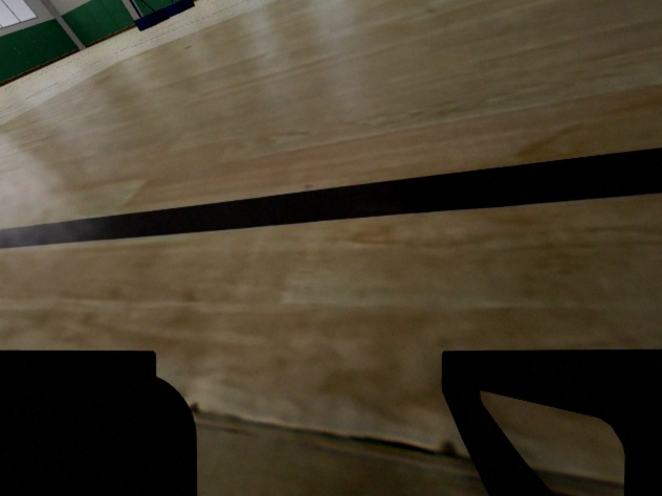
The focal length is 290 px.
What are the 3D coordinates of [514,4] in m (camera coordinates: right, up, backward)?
(0.257, 0.340, -0.404)

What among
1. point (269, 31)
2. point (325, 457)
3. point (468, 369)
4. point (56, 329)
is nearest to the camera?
point (468, 369)

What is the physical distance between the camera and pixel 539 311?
0.424ft

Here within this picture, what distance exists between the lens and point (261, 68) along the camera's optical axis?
59.3 cm

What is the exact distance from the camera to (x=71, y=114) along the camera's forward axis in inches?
36.91

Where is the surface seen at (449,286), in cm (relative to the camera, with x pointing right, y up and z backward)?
(6.1, -2.0, -15.0)

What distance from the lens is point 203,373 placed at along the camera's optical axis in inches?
6.22

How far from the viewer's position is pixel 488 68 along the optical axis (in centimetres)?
29.9

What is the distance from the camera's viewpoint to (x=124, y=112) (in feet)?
2.32

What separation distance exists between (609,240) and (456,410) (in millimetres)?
123

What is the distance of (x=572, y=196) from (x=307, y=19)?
939 millimetres

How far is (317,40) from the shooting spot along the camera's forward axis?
0.61 m

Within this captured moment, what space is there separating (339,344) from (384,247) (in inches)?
2.61

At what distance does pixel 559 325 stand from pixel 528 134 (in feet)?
0.50

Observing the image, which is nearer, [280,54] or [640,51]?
[640,51]

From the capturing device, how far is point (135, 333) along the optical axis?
0.634 feet

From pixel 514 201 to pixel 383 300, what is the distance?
0.10 m

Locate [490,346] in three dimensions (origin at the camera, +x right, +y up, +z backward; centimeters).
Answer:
(6.9, -4.3, -12.6)

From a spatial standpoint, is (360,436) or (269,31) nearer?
(360,436)

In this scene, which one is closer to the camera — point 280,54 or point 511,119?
point 511,119

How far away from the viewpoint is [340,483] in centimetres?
10.9

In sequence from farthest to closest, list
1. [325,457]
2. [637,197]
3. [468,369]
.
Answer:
[637,197] > [325,457] > [468,369]

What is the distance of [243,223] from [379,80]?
26.4 cm
